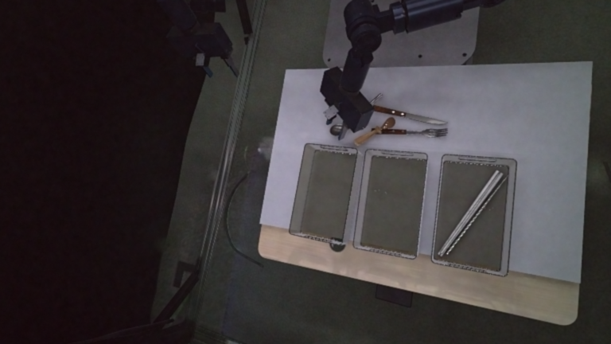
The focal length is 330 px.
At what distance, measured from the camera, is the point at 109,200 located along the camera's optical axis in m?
1.56

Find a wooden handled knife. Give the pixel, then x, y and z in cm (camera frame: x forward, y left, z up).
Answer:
(401, 115), at (91.0, -26.4, 15.7)

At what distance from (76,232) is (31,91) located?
60.5 centimetres

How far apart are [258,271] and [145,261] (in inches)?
25.08

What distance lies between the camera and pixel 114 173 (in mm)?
1588

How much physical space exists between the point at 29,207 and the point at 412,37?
1571 millimetres

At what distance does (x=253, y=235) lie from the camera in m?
1.72

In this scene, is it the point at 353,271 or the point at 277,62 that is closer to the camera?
the point at 353,271

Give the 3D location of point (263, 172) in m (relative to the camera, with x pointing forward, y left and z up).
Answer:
(1.760, 0.222, -0.002)

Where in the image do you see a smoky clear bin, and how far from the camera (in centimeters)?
[456, 198], 82.9 centimeters

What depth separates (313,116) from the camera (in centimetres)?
102.1

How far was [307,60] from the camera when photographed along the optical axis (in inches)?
70.17

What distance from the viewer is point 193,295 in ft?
5.78

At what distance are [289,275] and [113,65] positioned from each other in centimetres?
128.2

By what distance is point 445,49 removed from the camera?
1.12 meters

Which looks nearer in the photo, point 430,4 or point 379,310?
point 430,4

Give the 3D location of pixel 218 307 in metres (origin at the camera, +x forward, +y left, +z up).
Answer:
(1.719, 0.453, -0.706)

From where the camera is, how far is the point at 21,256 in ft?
4.14
